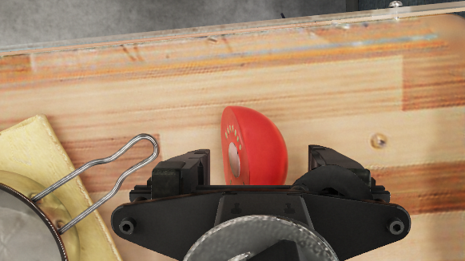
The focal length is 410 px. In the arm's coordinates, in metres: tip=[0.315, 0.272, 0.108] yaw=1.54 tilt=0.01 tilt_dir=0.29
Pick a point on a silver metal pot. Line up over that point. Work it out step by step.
Silver metal pot: pixel (22, 239)
Spot straight below the gripper: (258, 155)
Gap right in the image ~ -0.135 m
Gap up in the image ~ -0.048 m
Image right, in the arm's axes = (cos(yaw), sin(yaw)) = (cos(1.54), sin(1.54)) = (0.031, 1.000)
Image up, in the arm's axes = (-sin(yaw), cos(yaw)) = (-1.000, 0.031)
Move = gap right * image right + gap up * image up = -0.135 * (0.031, 1.000) + (-0.048) * (-1.000, 0.031) = (0.044, -0.136) m
Goal = tip + move = (0.315, 0.272) + (0.044, -0.136) = (0.359, 0.136) m
Length of the move = sqrt(0.044**2 + (-0.136)**2) = 0.143 m
Lined up before the move (within 0.02 m)? 0.143 >= 0.02, so no
